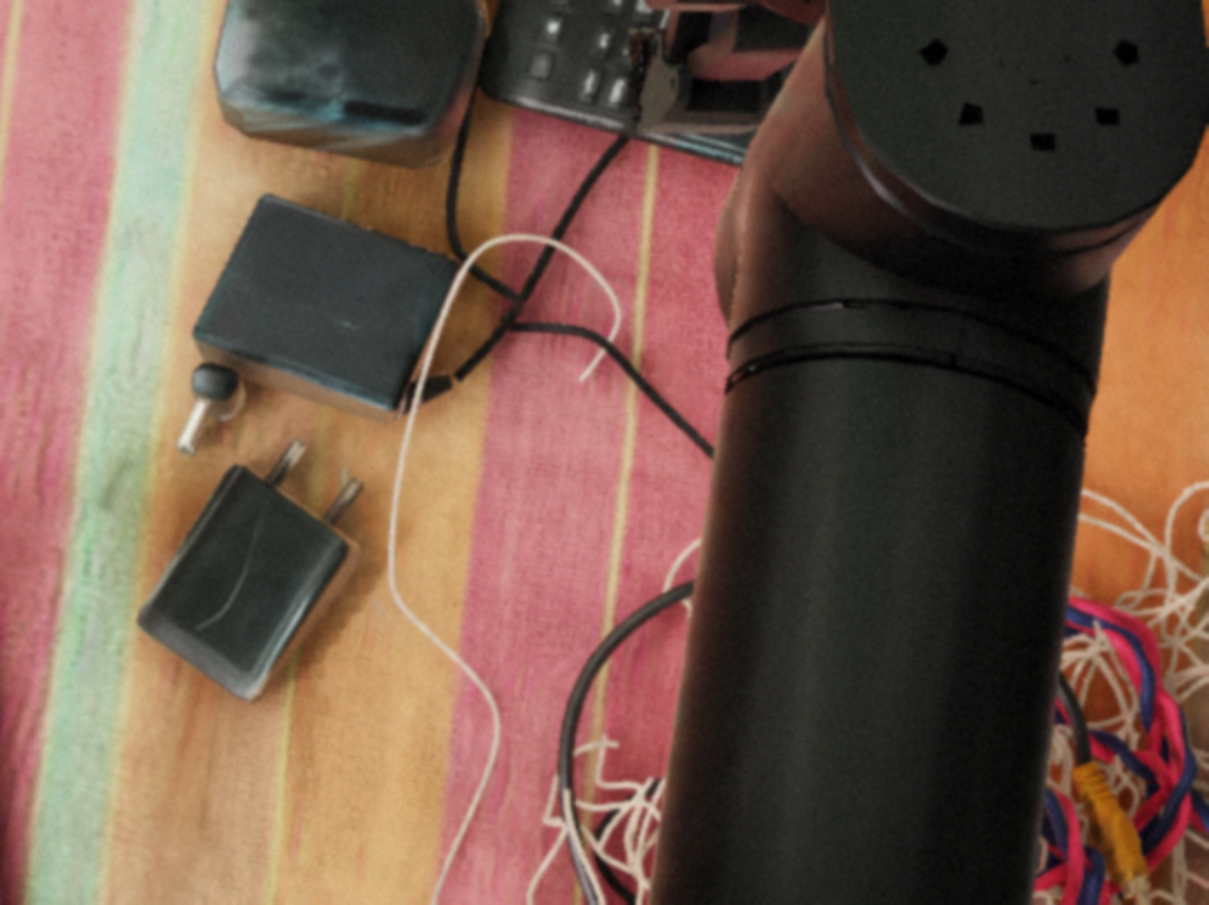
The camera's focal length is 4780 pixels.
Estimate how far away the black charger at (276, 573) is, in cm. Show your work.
Physical size ≈ 4.6 cm
Opposite edges: (196, 517), (327, 610)
Size in pixels = √((327 − 196)² + (610 − 517)²) = 161 px
Distance from the camera = focal length × physical size / size in pixels = 4780 × 4.6 / 161 = 136.6 cm
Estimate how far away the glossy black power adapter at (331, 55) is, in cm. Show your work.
Physical size ≈ 7.3 cm
Opposite edges: (218, 33), (474, 83)
Size in pixels = √((474 − 218)² + (83 − 33)²) = 261 px
Distance from the camera = focal length × physical size / size in pixels = 4780 × 7.3 / 261 = 133.7 cm
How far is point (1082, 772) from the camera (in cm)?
130.4
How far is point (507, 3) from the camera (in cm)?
135.4
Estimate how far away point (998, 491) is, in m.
0.94
